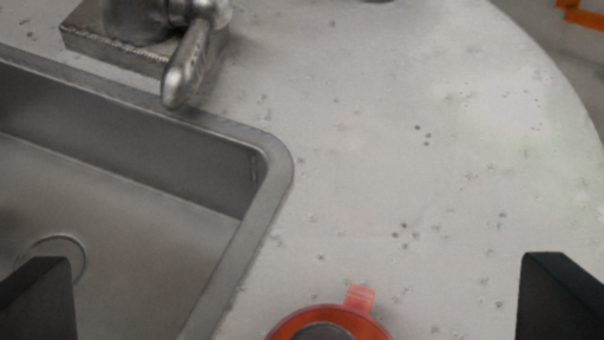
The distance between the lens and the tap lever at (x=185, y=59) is 338 mm.
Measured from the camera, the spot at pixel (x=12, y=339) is 96 mm away.
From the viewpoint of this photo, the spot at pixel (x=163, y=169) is 395 mm away.
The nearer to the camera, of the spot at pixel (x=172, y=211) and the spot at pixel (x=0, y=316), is the spot at pixel (x=0, y=316).
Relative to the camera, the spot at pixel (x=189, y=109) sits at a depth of 366 mm.
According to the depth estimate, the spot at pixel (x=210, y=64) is 387 mm from the camera.
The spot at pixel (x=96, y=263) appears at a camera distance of 380 mm.
